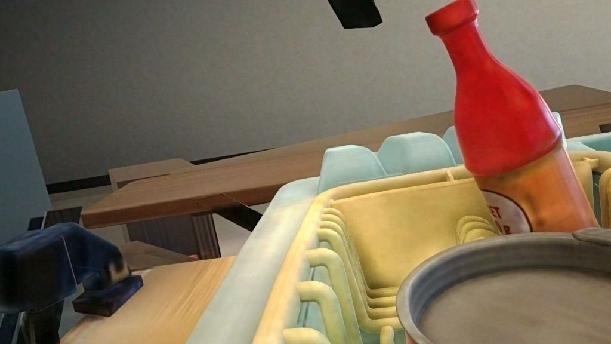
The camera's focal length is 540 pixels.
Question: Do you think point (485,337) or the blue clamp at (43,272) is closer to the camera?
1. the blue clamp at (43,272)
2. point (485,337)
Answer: 2

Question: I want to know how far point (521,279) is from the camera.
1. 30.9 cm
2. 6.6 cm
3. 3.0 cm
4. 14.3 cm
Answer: 4

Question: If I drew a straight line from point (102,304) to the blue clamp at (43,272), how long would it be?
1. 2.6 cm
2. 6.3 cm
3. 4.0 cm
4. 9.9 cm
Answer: 2

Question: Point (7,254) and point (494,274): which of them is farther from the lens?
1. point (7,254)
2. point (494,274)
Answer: 1

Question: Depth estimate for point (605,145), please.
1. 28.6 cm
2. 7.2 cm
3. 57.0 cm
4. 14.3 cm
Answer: 1

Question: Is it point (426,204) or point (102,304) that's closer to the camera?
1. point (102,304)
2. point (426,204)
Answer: 2

